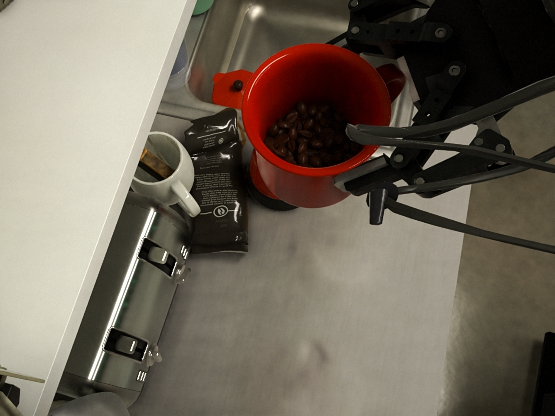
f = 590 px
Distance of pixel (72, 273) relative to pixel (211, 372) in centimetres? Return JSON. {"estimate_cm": 51}
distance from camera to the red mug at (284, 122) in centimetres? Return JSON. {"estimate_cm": 41}
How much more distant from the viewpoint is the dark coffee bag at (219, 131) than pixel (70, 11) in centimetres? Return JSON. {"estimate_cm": 47}
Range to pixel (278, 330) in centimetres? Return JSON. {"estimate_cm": 86}
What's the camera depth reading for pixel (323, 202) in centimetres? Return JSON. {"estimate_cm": 40}
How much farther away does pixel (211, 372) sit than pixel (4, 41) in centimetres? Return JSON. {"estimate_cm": 40}
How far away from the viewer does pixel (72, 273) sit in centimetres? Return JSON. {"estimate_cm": 38}
